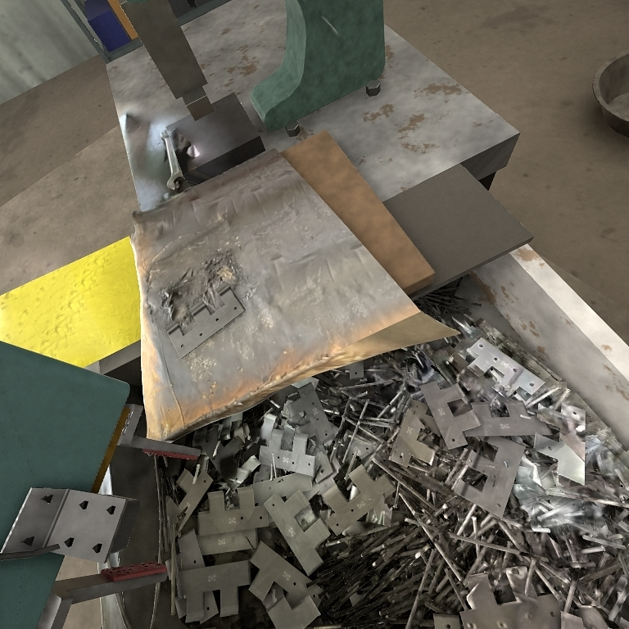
- the tan sheet at [201, 241] camera range: 46.4 cm
- viewer distance to the surface at [485, 585]: 32.5 cm
- depth at the surface at [278, 371]: 34.8 cm
